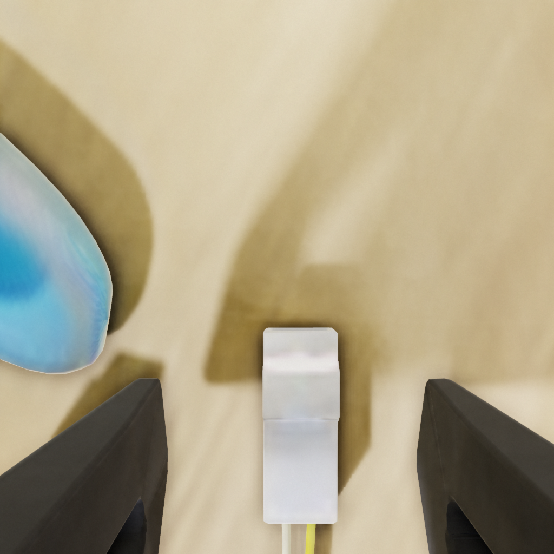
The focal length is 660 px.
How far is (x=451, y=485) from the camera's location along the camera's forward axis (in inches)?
2.75

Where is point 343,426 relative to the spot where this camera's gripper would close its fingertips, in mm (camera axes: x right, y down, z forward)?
(8, 3, 11)

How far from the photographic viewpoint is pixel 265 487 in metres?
0.088

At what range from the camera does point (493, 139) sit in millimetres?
97

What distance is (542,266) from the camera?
3.79 inches

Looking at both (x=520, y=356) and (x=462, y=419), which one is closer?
(x=462, y=419)

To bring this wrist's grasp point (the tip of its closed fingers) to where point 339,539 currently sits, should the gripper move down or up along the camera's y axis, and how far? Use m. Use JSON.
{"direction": "down", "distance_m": 0.019}

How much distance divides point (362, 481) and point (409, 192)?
42 millimetres

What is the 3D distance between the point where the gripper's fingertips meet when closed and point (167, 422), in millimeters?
21

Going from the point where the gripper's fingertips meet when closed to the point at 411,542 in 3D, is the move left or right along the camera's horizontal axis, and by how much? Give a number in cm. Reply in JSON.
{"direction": "right", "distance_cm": 1.7}

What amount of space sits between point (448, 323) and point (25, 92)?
70 mm

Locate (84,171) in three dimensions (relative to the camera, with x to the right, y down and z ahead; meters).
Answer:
(-0.028, -0.015, 0.097)

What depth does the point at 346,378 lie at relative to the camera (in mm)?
96

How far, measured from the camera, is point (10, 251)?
0.284ft

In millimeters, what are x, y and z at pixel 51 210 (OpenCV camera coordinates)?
(-30, -9, 88)

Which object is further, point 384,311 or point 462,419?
point 384,311

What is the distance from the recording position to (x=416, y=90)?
97mm

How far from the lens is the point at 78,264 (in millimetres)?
88

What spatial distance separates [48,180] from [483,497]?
6.8 centimetres

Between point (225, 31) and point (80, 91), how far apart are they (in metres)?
0.023

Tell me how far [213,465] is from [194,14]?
6.6 cm

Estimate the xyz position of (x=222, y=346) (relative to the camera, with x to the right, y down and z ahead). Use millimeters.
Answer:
(-8, 10, 96)

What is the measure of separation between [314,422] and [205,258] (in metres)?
0.028

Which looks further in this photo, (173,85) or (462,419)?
(173,85)

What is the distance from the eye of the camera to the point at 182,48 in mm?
97
